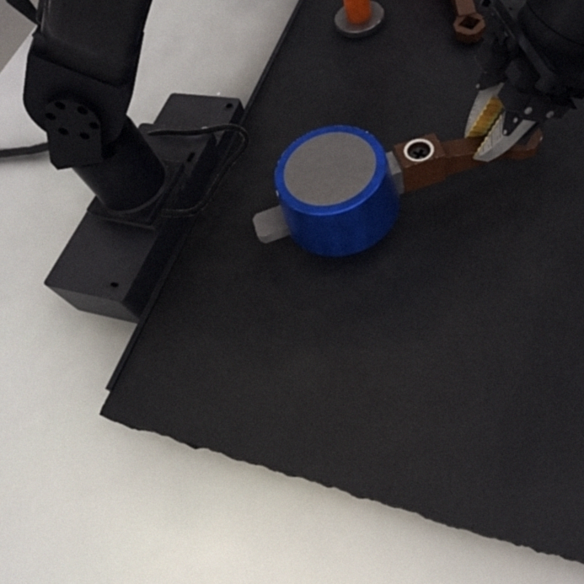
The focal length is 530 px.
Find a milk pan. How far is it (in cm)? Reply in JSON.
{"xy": [357, 190], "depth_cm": 40.2}
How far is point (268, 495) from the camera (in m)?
0.402
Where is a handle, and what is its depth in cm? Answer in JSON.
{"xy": [452, 154], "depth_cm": 43.4}
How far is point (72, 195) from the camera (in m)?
0.584
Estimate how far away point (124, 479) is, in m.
0.427
